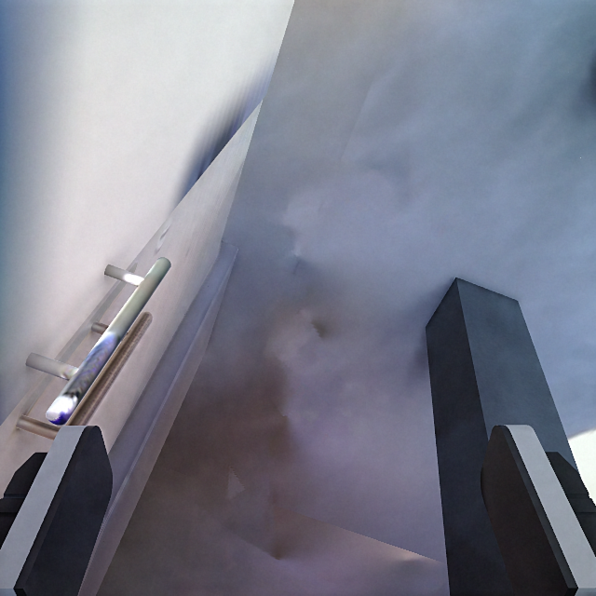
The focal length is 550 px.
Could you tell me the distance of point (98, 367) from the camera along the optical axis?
0.299 m

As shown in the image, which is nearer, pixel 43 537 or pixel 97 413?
pixel 43 537

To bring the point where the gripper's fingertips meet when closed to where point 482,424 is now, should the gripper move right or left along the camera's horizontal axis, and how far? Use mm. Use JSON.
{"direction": "right", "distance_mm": 267}

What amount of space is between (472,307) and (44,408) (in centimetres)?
85.5

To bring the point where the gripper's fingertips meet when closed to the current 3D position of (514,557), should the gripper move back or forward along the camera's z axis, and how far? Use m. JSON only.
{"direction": "back", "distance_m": 0.021}

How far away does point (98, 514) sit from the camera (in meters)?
0.118

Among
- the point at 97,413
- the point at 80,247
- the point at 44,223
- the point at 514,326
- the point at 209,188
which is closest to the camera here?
the point at 44,223

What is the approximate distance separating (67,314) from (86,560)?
0.238 metres

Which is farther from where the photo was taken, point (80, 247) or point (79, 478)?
point (80, 247)

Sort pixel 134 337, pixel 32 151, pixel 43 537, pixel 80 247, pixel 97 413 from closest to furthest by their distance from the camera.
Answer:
pixel 43 537 < pixel 32 151 < pixel 80 247 < pixel 134 337 < pixel 97 413

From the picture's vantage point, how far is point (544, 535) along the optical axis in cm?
9.4

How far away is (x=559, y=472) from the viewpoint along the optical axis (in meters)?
0.110

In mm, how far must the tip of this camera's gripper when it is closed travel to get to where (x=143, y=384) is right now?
666

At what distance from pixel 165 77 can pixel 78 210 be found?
0.115m

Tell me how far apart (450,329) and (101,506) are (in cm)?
99.5

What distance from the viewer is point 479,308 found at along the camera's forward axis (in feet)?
3.467

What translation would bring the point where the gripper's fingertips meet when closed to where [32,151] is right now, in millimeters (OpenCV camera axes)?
(-103, -88, 87)

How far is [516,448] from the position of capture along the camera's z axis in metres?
0.110

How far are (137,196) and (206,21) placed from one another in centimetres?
13.4

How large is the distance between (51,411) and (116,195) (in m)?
0.137

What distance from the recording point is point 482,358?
3.028 feet

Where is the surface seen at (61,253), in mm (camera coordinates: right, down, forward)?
(-121, -23, 283)

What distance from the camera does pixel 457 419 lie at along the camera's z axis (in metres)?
0.881

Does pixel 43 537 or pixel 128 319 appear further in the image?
pixel 128 319

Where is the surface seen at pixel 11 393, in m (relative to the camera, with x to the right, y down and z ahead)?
(-0.148, 0.049, 0.285)

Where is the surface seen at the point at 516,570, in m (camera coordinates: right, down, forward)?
(0.042, 0.053, 0.107)

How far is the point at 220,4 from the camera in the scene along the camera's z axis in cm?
41.1
